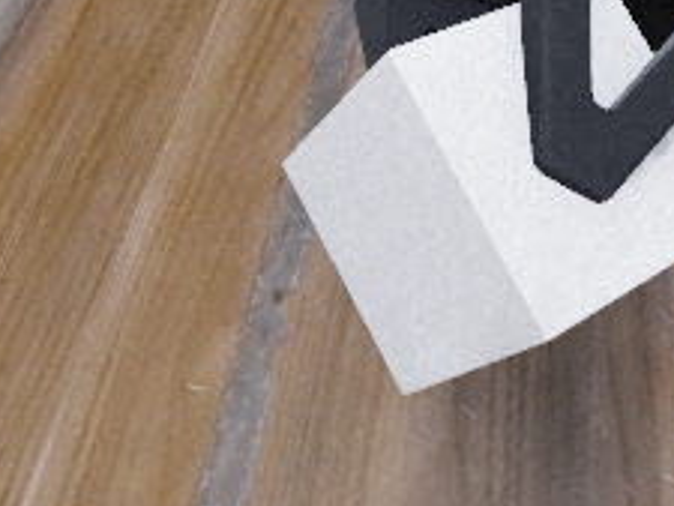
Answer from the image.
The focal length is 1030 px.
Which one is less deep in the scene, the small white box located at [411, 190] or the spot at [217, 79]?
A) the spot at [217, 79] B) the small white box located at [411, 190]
B
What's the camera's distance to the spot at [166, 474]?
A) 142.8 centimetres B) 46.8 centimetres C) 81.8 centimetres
B
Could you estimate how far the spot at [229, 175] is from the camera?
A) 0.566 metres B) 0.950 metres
A
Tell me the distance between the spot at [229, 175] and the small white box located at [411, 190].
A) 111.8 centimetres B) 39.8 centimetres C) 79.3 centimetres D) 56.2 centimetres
B
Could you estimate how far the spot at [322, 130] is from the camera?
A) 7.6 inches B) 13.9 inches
A
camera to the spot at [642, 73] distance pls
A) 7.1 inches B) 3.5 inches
A
